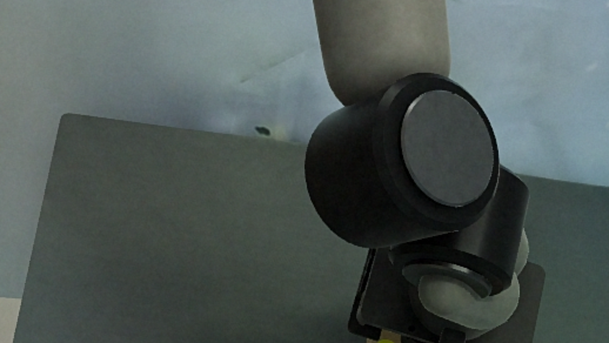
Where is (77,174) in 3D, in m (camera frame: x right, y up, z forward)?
(-0.178, -0.003, 0.684)

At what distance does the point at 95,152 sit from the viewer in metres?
0.71

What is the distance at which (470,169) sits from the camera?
32.7 centimetres

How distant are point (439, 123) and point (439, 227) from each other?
40 millimetres

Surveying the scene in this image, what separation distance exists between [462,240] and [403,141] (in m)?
0.07

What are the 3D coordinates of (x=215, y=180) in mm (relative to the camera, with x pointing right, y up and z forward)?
(-73, -8, 717)

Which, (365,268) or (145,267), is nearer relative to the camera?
(365,268)

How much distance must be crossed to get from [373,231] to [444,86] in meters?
0.07

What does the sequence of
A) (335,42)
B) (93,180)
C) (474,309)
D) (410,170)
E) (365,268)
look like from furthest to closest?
(93,180), (365,268), (474,309), (335,42), (410,170)

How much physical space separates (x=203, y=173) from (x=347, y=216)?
15.43 inches

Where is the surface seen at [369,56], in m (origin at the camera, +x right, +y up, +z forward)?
(0.026, 0.045, 0.334)

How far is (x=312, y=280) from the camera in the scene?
655 millimetres

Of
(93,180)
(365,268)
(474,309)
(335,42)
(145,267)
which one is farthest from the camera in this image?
(93,180)

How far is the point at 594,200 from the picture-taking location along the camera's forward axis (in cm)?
82.5

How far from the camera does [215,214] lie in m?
0.69

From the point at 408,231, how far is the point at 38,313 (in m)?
0.34

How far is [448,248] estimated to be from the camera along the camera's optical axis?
35.9 cm

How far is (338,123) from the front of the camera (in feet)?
1.13

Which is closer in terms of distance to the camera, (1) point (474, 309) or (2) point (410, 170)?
(2) point (410, 170)

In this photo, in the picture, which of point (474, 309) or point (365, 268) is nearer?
point (474, 309)

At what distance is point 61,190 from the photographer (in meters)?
0.67

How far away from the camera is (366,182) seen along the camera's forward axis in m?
0.32

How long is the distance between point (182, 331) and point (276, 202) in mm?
161
